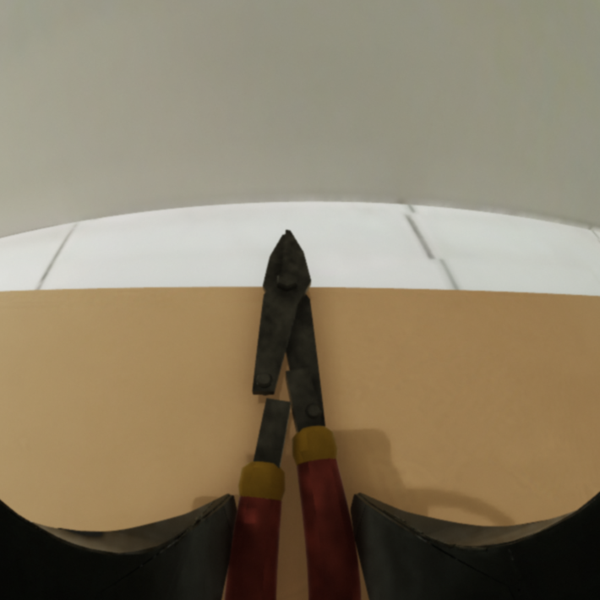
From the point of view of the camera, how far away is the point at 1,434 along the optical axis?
108 millimetres

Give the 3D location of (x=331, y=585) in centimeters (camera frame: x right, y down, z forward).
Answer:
(1.1, 9.4, 7.3)

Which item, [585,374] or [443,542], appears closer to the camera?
[443,542]

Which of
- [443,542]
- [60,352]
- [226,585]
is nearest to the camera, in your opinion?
[443,542]

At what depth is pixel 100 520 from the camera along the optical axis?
0.094 meters

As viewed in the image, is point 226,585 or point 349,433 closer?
point 226,585

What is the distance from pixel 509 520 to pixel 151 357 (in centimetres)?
19.8

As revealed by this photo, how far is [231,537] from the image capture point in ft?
0.289

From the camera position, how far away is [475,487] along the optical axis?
0.112 m

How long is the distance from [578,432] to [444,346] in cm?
10.7

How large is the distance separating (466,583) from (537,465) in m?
0.136

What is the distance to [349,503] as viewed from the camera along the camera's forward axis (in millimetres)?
110

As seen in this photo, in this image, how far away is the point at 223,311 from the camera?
0.173 meters

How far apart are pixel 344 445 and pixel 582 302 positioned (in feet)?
0.788

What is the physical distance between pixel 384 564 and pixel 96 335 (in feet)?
0.587

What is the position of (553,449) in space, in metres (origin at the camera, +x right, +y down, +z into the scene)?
(0.139, 0.080, 0.119)

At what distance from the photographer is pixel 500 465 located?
117 millimetres

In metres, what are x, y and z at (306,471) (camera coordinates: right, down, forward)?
(0.003, 0.063, 0.103)

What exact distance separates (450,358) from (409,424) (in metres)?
0.048

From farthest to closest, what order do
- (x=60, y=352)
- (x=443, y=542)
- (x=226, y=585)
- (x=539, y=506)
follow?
(x=60, y=352)
(x=539, y=506)
(x=226, y=585)
(x=443, y=542)

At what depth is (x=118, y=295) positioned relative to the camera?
0.178 metres

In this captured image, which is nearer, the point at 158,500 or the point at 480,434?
the point at 158,500

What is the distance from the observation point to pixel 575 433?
123 mm
